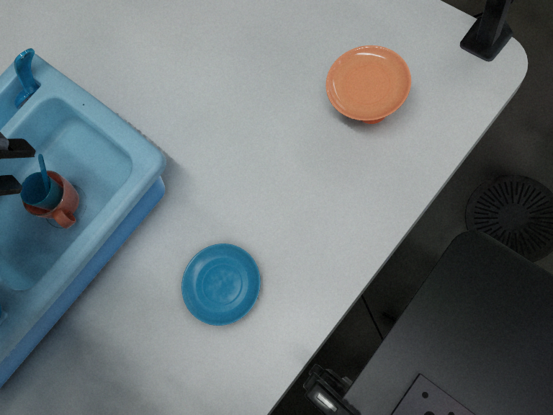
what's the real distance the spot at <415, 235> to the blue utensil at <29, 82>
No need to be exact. 36 inches
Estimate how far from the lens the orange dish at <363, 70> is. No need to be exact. 24 inches
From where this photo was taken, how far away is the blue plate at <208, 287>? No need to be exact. 25 inches
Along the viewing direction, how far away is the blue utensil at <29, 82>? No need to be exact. 26 inches
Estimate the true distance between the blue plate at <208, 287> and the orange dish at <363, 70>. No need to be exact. 13 inches
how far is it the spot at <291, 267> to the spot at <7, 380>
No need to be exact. 15 inches
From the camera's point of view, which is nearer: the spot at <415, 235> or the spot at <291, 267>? the spot at <291, 267>
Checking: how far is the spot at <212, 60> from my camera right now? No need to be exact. 28 inches
